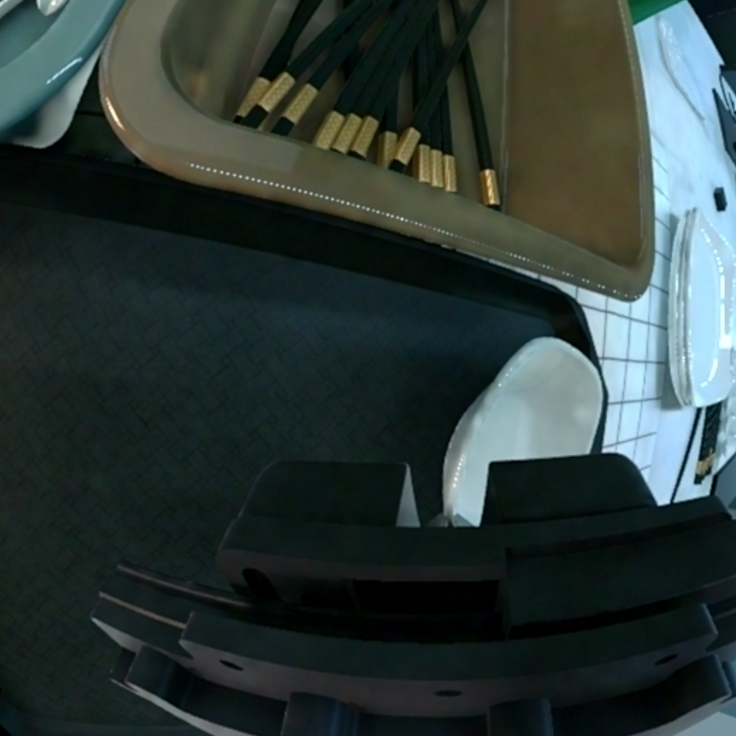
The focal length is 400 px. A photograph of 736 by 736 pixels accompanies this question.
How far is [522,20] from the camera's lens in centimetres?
19.4

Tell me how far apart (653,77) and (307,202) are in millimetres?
575

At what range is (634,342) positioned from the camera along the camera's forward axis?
31.6 centimetres

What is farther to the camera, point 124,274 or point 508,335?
point 508,335

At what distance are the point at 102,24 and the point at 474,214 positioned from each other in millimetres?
108

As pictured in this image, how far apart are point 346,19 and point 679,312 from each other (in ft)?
1.30

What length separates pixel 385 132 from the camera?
0.555ft

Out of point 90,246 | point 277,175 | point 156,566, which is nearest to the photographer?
point 277,175

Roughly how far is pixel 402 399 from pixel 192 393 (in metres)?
0.10

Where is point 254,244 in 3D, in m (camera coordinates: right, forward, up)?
(-0.048, 0.157, 0.050)

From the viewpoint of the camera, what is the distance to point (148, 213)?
13.3 centimetres

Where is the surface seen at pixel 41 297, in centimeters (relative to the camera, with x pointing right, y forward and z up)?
(-12.9, 12.0, 2.3)

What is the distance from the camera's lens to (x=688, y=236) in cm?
31.0

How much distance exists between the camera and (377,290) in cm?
18.7

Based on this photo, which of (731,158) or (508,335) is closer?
(508,335)

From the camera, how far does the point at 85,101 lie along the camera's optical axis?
0.380 ft

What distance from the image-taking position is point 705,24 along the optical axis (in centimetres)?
54.6
